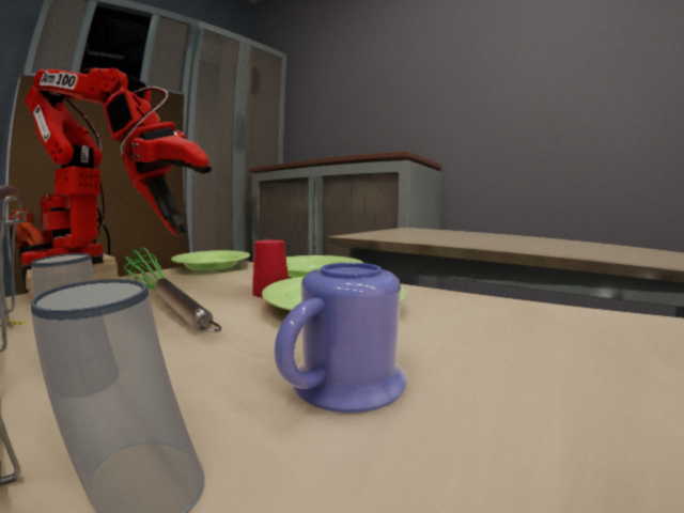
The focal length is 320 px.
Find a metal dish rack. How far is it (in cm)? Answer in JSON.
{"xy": [3, 346], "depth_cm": 10.5}
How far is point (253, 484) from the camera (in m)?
0.09
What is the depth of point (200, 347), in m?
0.19
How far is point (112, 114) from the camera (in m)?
0.22
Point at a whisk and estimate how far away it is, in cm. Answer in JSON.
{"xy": [203, 322], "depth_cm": 21.7}
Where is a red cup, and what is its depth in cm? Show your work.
Position in the image: (263, 266)
Endpoints: (253, 268), (287, 268)
Size in the image = 287 − 253 = 34 px
Actual size ≈ 3.5 cm
Distance = focal length × actual size / size in the image = 320 × 3.5 / 34 = 32.9 cm
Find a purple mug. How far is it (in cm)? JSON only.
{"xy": [350, 339], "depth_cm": 13.3}
